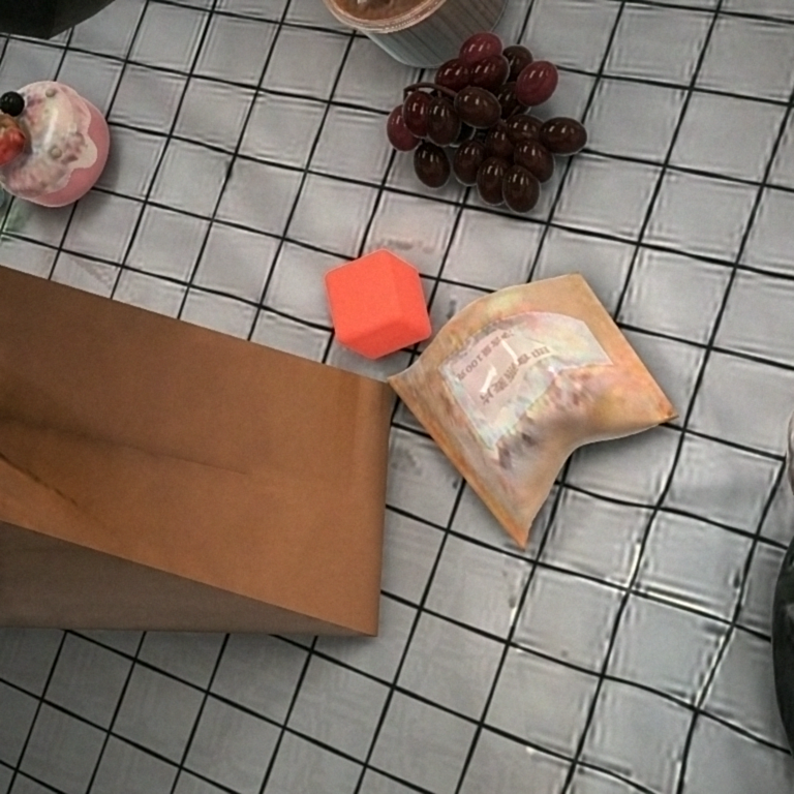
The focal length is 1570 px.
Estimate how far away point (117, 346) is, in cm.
59.3
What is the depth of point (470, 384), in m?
0.689
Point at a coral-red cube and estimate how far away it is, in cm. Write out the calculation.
Location: (370, 292)
Edge pixels: (366, 255), (388, 353)
Span in pixels = √((388 − 366)² + (353 − 255)²) = 100 px
Actual span ≈ 5.1 cm
Distance from the camera = focal length × actual span / span in pixels = 1570 × 5.1 / 100 = 80.1 cm
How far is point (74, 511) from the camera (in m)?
0.564
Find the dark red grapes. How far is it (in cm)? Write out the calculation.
Location: (500, 90)
Edge pixels: (436, 189), (540, 60)
Span in pixels = √((540 − 436)² + (189 − 60)²) = 166 px
Actual span ≈ 8.2 cm
Distance from the camera = focal length × actual span / span in pixels = 1570 × 8.2 / 166 = 77.6 cm
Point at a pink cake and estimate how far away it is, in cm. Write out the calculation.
Location: (48, 132)
Edge pixels: (54, 81), (54, 206)
Span in pixels = 206 − 81 = 125 px
Actual span ≈ 6.9 cm
Distance from the camera = focal length × actual span / span in pixels = 1570 × 6.9 / 125 = 86.7 cm
